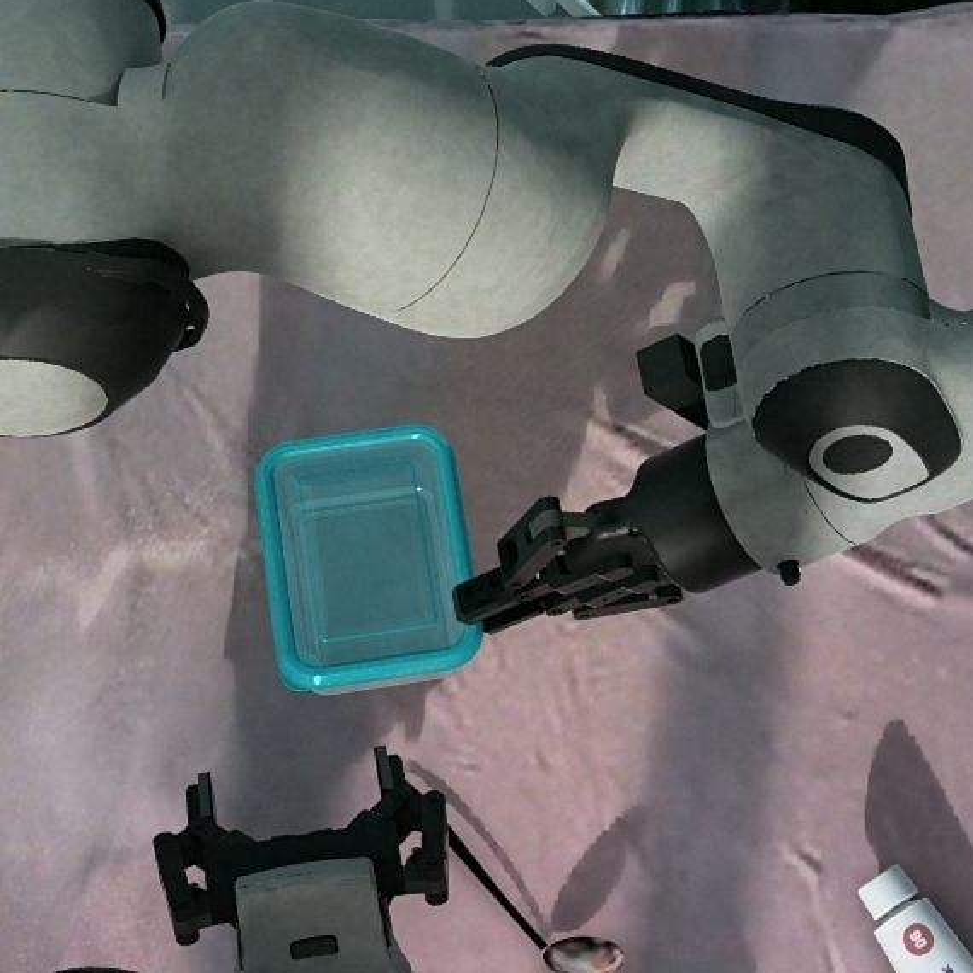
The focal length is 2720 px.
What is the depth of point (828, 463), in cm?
124.5
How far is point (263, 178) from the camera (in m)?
1.01
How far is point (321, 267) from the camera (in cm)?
104.4
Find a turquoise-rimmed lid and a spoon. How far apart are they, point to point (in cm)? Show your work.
Turquoise-rimmed lid: at (342, 584), depth: about 144.4 cm
Spoon: at (593, 960), depth: about 141.1 cm
Difference in the image plane: about 23.6 cm
Depth difference = 144.4 - 141.1 = 3.3 cm
Distance = sqrt(difference in the image plane^2 + depth difference^2) = sqrt(23.6^2 + 3.3^2) = 23.8 cm
